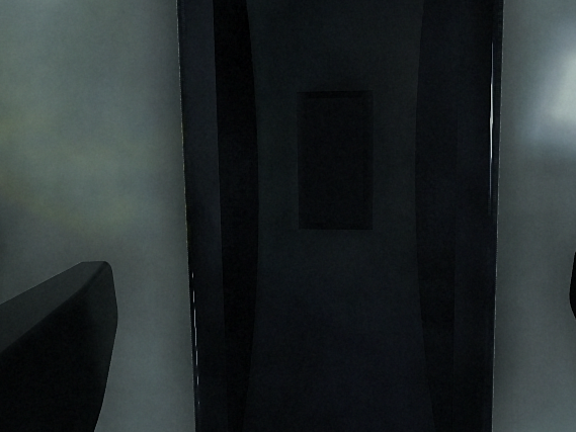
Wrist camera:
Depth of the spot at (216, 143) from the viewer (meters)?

0.111

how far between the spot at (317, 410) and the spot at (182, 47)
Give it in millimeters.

61

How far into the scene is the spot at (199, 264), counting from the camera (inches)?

4.5

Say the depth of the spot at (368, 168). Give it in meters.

0.108

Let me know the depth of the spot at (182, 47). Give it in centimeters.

11.0

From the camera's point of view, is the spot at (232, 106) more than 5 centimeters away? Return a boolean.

true

